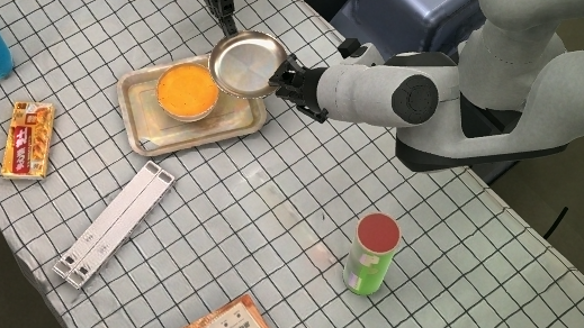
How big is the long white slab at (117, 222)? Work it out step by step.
Real size ≈ 25.6 cm
Opposite edges: (66, 280), (165, 170)
Size in pixels = √((165 - 66)² + (280 - 170)²) = 148 px
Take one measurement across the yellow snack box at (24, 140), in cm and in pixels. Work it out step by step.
Real size ≈ 7.7 cm
Opposite edges: (8, 138), (49, 143)
Size in pixels = √((49 - 8)² + (143 - 138)²) = 41 px
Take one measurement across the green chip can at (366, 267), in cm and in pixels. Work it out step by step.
Real size ≈ 6.4 cm
Opposite edges: (346, 260), (384, 275)
Size in pixels = √((384 - 346)² + (275 - 260)²) = 41 px
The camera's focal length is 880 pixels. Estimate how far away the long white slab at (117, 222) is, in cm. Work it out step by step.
Distance = focal length × real size / size in pixels = 880 × 25.6 / 148 = 152.2 cm
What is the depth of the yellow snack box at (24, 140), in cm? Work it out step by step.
Distance = focal length × real size / size in pixels = 880 × 7.7 / 41 = 165.3 cm
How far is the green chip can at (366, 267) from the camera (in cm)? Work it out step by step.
Distance = focal length × real size / size in pixels = 880 × 6.4 / 41 = 137.4 cm
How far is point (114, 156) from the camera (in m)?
1.603
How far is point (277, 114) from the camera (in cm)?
163.9
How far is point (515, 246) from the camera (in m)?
1.503
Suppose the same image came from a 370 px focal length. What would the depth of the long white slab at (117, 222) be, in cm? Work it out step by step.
Distance = focal length × real size / size in pixels = 370 × 25.6 / 148 = 64.0 cm
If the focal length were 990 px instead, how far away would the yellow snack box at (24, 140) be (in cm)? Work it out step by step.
Distance = focal length × real size / size in pixels = 990 × 7.7 / 41 = 185.9 cm
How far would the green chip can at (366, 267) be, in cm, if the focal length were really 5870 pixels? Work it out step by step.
Distance = focal length × real size / size in pixels = 5870 × 6.4 / 41 = 916.3 cm
